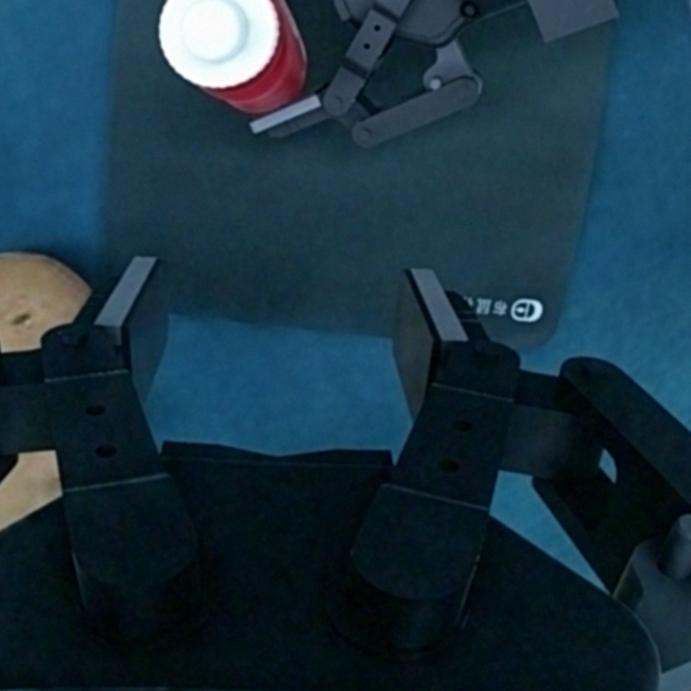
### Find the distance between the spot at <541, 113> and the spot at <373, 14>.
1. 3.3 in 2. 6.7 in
2

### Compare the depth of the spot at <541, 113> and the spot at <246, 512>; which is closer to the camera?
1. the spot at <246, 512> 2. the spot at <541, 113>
1

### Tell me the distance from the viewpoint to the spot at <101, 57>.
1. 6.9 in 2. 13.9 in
2

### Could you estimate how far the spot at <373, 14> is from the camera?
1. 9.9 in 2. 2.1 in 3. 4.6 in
1

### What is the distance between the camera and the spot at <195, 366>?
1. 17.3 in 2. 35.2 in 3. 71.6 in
1

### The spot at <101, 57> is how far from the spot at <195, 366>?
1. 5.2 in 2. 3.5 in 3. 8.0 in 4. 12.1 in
3

